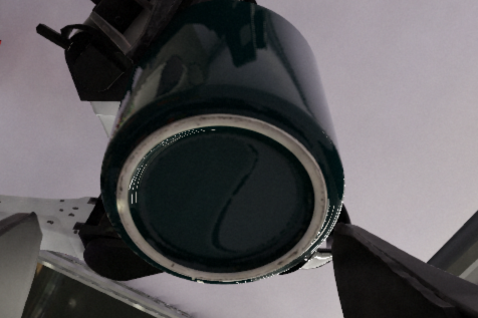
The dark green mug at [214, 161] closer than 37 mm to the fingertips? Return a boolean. True
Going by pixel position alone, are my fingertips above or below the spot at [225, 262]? Above.
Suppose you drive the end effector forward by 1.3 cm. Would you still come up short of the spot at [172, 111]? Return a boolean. True
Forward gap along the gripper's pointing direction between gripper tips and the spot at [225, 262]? 1.1 cm.
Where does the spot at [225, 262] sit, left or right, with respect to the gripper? Right.
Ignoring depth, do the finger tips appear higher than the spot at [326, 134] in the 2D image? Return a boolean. False.
